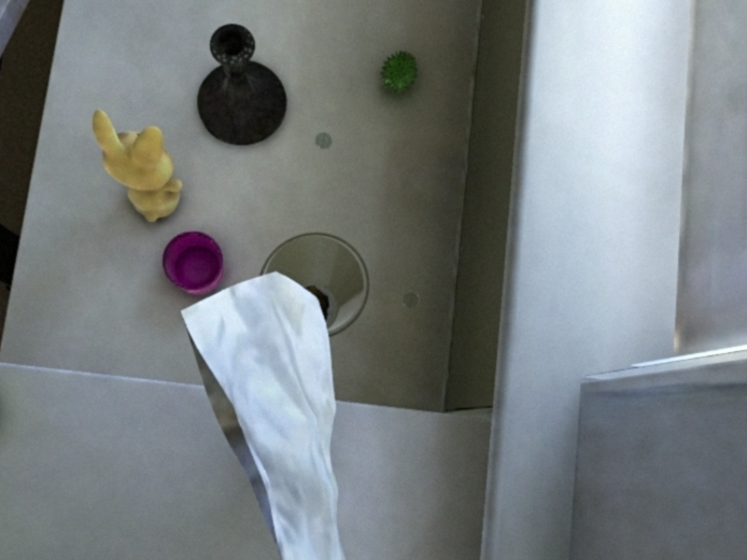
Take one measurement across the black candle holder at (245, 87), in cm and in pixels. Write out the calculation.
Actual size ~ 9.0 cm
Opposite edges: (198, 110), (268, 67)
Size in pixels = sqrt((268 - 198)**2 + (110 - 67)**2) = 82 px
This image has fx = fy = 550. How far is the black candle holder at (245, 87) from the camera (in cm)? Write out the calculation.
Depth = focal length * actual size / size in pixels = 550 * 9.0 / 82 = 60.4 cm
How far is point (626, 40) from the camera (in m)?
0.300
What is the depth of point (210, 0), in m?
0.607
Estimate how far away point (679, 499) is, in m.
0.199
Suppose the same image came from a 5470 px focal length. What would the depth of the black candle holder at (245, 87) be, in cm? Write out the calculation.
Depth = focal length * actual size / size in pixels = 5470 * 9.0 / 82 = 600.4 cm
